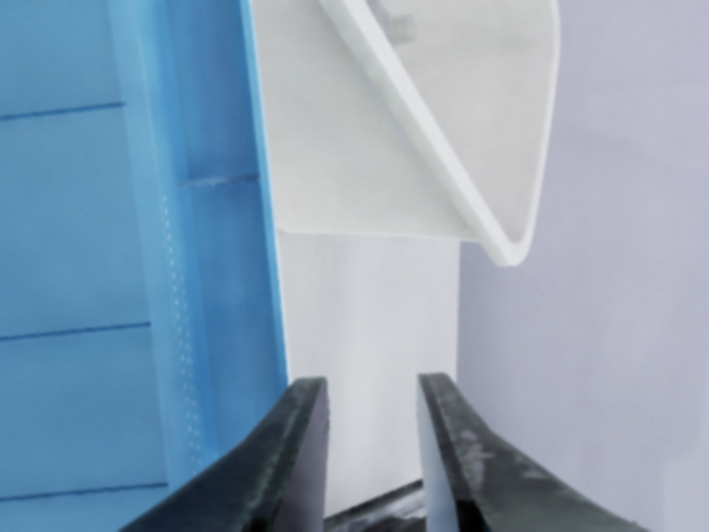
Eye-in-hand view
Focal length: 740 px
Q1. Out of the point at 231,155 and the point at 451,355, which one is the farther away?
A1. point at 451,355

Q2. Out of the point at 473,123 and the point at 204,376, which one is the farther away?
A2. point at 473,123

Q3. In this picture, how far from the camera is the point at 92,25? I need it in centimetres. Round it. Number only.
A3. 16

